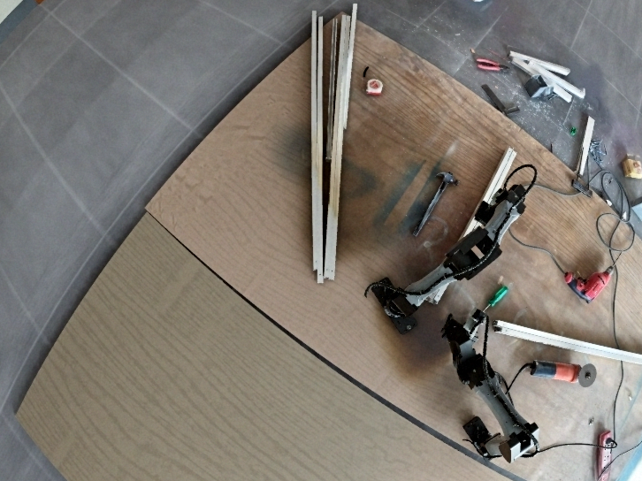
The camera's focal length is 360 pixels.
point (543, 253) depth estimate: 1224 millimetres
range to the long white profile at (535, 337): 1122 millimetres
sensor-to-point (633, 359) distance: 1081 millimetres
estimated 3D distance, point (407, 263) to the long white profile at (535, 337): 572 millimetres
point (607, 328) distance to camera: 1156 millimetres
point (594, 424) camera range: 1076 millimetres
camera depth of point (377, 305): 1200 millimetres
